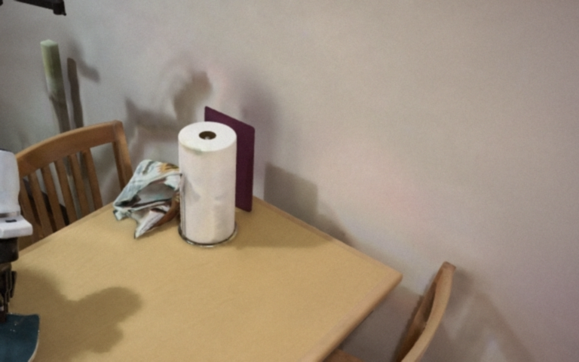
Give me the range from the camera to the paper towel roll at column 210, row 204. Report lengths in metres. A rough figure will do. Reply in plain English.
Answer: The camera sees the paper towel roll at column 210, row 204 at a depth of 1.6 m.
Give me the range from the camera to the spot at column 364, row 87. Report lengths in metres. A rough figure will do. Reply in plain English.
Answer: The camera sees the spot at column 364, row 87 at a depth of 1.5 m.
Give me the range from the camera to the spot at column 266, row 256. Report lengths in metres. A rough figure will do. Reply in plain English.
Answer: The camera sees the spot at column 266, row 256 at a depth of 1.6 m.
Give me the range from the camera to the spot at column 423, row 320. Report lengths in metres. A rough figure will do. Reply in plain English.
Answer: The camera sees the spot at column 423, row 320 at a depth of 1.6 m.
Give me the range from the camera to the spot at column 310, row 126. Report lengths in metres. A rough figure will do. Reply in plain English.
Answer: The camera sees the spot at column 310, row 126 at a depth of 1.7 m.
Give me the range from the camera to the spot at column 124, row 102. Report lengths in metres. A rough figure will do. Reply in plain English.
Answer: The camera sees the spot at column 124, row 102 at a depth of 2.2 m.
